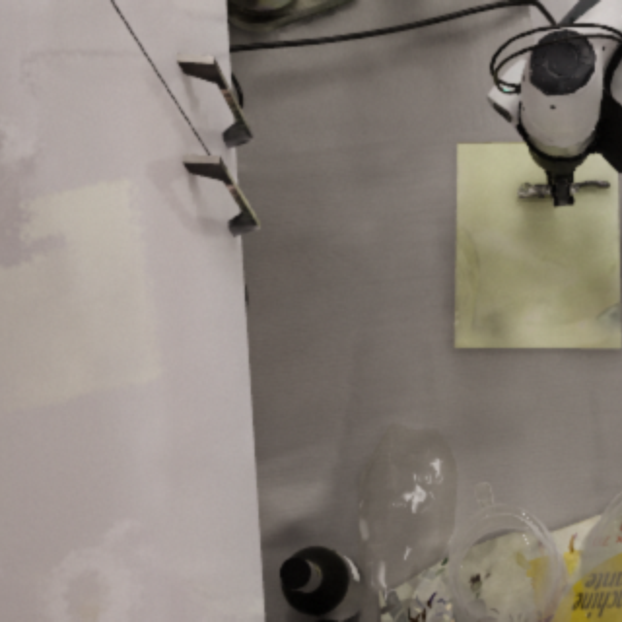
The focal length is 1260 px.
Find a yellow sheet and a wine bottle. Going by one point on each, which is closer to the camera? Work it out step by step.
Yellow sheet: pixel (564, 282), depth ≈ 160.3 cm
Wine bottle: pixel (335, 578), depth ≈ 132.9 cm
Comparison: 132.9 < 160.3
Closer: wine bottle
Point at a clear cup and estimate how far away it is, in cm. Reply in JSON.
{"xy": [619, 580], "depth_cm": 134.5}
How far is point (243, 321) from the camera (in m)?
1.093
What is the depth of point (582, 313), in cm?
159.1
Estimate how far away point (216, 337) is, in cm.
97.8
